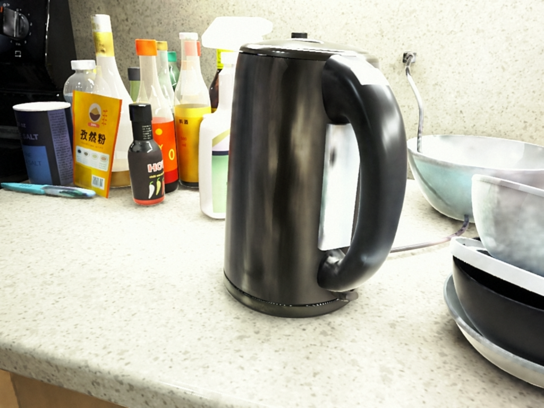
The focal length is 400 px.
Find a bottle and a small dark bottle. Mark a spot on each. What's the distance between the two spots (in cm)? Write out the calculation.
Bottle: at (193, 84), depth ≈ 66.8 cm
Small dark bottle: at (146, 156), depth ≈ 61.0 cm
Gap across the image ≈ 14.0 cm
Depth gap = 66.8 - 61.0 = 5.8 cm
Distance = sqrt(gap across the image^2 + depth gap^2) = sqrt(14.0^2 + 5.8^2) = 15.2 cm
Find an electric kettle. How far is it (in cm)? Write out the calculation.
Pixel: (321, 246)
Edge pixels: (310, 304), (324, 39)
Size in the image = sqrt((324 - 310)^2 + (304 - 39)^2) = 265 px
Real size ≈ 22.7 cm
Depth = focal length * real size / size in the image = 400 * 22.7 / 265 = 34.3 cm
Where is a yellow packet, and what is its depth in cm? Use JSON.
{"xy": [87, 153], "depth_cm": 68.6}
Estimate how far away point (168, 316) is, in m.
0.378
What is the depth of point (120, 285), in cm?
42.7
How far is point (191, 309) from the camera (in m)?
0.389
